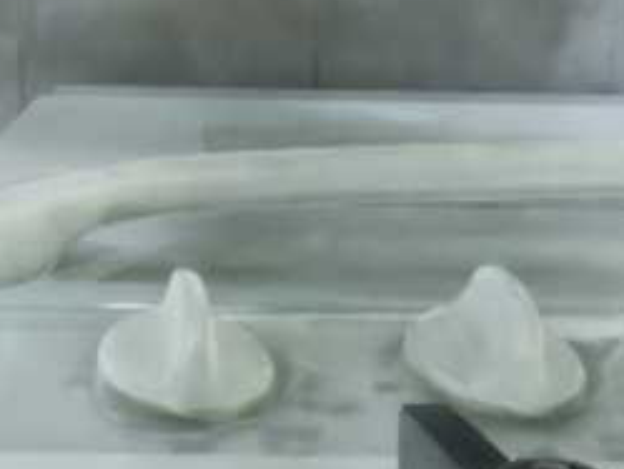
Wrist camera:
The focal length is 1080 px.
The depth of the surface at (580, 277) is 0.415 m.
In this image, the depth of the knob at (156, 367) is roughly 0.288 m.
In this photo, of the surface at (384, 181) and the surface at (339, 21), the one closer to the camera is the surface at (384, 181).
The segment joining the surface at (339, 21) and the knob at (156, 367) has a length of 0.883 m.
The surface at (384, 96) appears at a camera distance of 1.052 m.
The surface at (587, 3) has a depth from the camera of 1.160 m.
